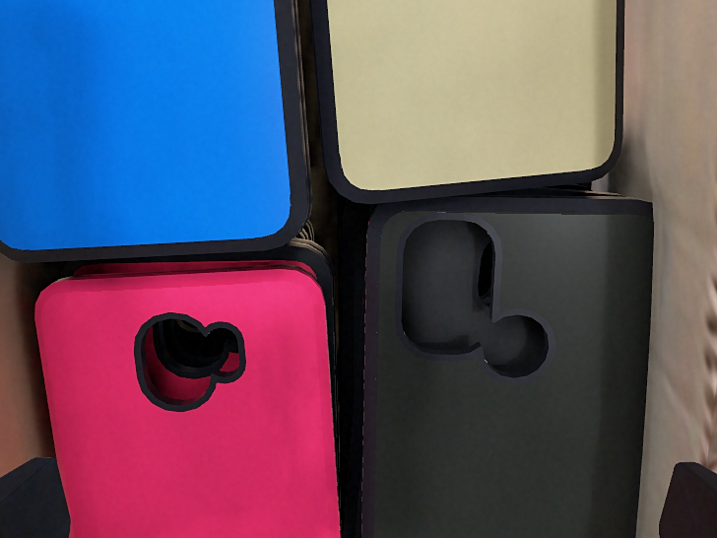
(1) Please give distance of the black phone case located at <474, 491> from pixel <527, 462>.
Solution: ~1.6 cm
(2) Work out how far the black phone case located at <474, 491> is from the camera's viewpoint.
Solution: ~19.4 cm
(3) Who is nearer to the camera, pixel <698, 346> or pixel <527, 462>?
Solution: Pixel <698, 346>
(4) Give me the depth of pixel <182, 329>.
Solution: ~21.4 cm
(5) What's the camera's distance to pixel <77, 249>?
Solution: ~16.6 cm
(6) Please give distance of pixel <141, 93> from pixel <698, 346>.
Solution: ~13.3 cm
